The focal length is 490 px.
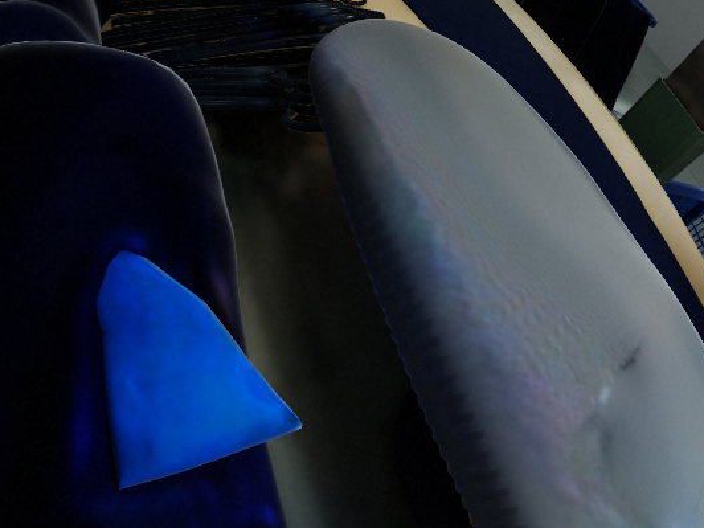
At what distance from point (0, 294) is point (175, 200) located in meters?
0.126

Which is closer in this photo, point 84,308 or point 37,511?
point 37,511

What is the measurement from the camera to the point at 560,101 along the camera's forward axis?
0.729 meters

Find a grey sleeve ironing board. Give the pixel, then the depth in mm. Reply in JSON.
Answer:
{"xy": [484, 252], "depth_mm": 257}

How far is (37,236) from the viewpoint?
0.774 ft

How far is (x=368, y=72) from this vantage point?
0.322 meters

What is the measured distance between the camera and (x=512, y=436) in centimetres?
21.4

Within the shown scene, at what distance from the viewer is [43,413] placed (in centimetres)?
21.5

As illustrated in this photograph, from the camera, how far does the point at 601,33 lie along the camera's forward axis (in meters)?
1.276

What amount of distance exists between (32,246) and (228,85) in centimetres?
25.2

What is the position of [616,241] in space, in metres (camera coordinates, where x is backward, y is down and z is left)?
(-0.320, -0.020, -0.191)

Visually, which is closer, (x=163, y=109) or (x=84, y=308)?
(x=84, y=308)

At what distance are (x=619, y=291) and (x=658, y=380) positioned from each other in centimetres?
5.9

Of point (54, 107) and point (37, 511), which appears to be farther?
point (54, 107)

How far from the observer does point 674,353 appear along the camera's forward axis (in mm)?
266

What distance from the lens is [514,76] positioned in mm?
710

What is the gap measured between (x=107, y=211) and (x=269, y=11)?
1.031 feet

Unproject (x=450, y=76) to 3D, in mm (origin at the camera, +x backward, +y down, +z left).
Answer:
(-374, -152, -82)
